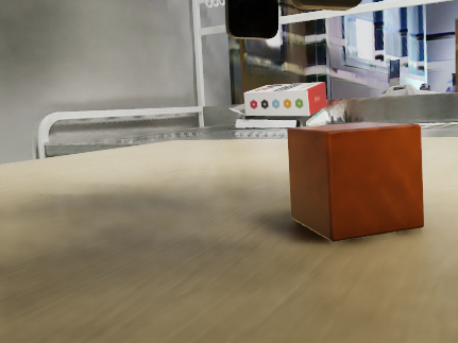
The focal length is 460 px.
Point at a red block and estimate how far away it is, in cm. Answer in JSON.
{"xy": [356, 188], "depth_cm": 16.2}
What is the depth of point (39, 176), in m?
0.39
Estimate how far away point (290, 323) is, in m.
0.10
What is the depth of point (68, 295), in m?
0.13
